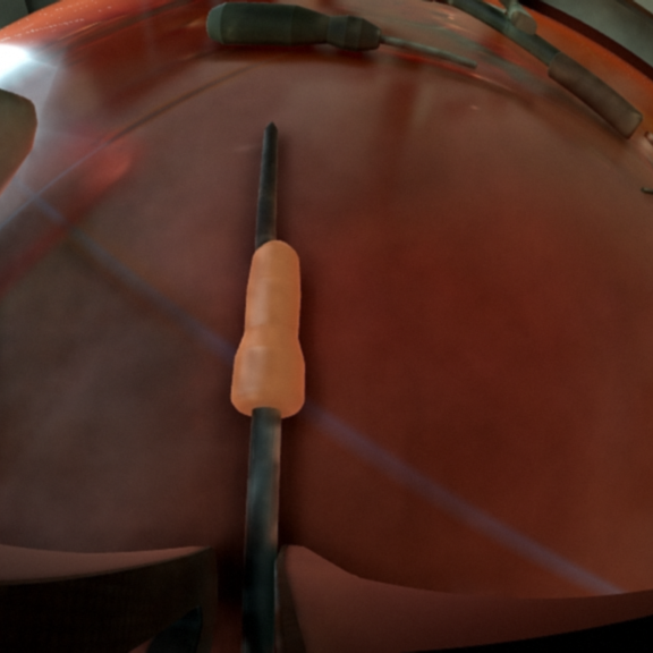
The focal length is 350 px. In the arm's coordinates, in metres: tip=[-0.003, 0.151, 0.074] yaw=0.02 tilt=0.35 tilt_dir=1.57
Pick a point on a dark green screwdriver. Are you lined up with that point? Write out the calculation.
Dark green screwdriver: pixel (293, 24)
Where the gripper would land: (249, 570)
Error right in the picture ~ 0.010 m
Error up in the picture ~ 0.276 m
Picture right, in the arm's axes = (cos(yaw), sin(yaw)) = (cos(0.02), sin(0.02)) = (1.000, 0.020)
Picture up, in the arm's axes = (-sin(yaw), cos(yaw)) = (-0.020, 1.000)
Move = error right * picture right + error up * picture up = 0.010 * (1.000, 0.020) + 0.276 * (-0.020, 1.000) = (0.004, 0.276) m
Target = tip + move = (-0.003, 0.151) + (0.004, 0.276) = (0.001, 0.427) m
Length of the move = sqrt(0.004**2 + 0.276**2) = 0.276 m
Lined up (within 0.02 m)? 0.276 >= 0.02, so no
